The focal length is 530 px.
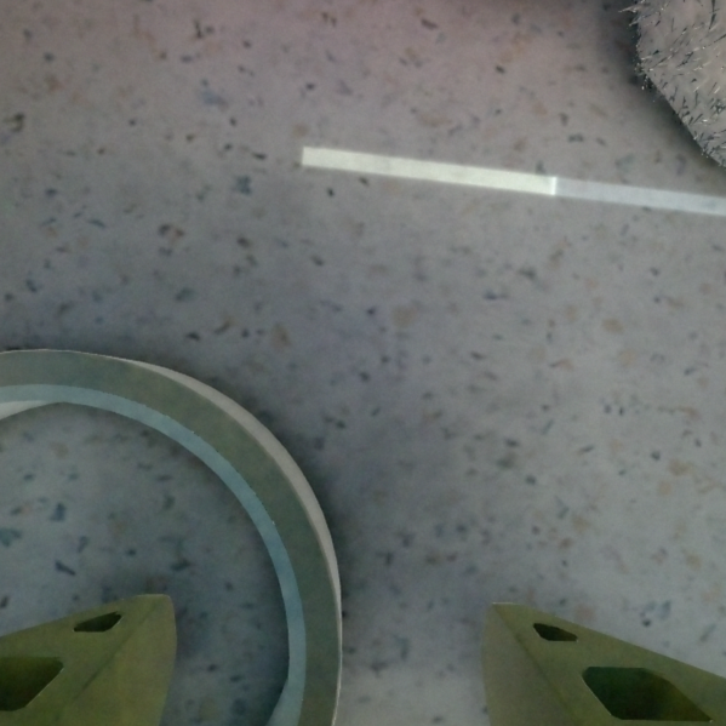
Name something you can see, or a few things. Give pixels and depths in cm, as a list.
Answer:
- pale ring [219, 423]: 8.3 cm

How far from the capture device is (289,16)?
0.351 ft

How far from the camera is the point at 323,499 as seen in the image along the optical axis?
10.2cm

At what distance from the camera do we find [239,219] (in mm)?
104

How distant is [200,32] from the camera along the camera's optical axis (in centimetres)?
10.6

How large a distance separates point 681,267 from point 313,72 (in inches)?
3.32

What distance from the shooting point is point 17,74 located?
0.10 metres

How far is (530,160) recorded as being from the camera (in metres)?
0.11

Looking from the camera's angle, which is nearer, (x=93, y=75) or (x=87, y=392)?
(x=87, y=392)

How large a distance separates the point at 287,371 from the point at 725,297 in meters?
0.09

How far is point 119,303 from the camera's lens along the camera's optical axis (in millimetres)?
102

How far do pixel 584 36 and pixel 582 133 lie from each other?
0.02m

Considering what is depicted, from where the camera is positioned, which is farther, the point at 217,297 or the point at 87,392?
the point at 217,297

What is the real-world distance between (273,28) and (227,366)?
0.07 meters

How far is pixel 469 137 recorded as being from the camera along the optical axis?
0.352ft

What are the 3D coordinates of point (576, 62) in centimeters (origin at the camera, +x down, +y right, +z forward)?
(-6.2, 4.4, 10.9)

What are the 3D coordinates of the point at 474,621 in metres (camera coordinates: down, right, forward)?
(0.049, 0.021, 0.102)
